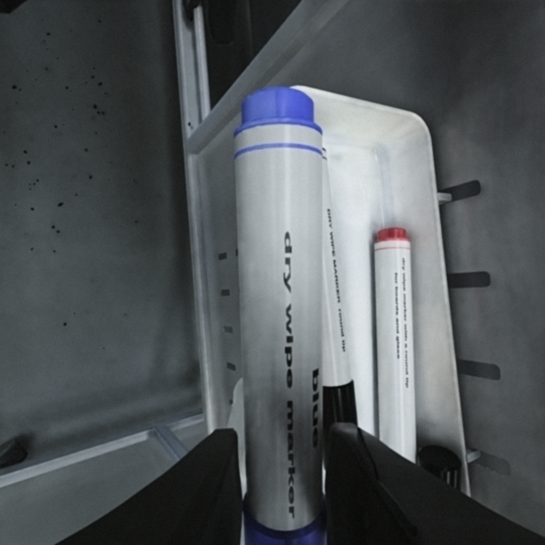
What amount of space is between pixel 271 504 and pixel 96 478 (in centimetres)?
76.9

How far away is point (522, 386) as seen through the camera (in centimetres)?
12.9

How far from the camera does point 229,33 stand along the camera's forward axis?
0.07 metres

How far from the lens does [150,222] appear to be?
73.5cm

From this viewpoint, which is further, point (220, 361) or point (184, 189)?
point (184, 189)

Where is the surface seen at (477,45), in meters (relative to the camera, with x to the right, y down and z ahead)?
(0.087, -0.096, 0.137)

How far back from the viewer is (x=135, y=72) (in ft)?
2.43

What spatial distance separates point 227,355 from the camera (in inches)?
13.88

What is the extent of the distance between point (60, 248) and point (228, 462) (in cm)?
71.8

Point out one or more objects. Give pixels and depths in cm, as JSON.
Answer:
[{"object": "white marker", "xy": [395, 285], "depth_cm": 15.1}]

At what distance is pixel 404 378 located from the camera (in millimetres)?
148

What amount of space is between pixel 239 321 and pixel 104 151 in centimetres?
58.0

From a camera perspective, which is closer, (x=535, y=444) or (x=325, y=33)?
(x=535, y=444)

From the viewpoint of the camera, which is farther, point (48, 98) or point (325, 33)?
point (48, 98)

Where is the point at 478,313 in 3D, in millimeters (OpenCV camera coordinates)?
(90, 18, 142)

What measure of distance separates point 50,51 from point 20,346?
0.58 m

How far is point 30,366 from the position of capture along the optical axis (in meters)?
0.59

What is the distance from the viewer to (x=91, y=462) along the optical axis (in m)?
0.64
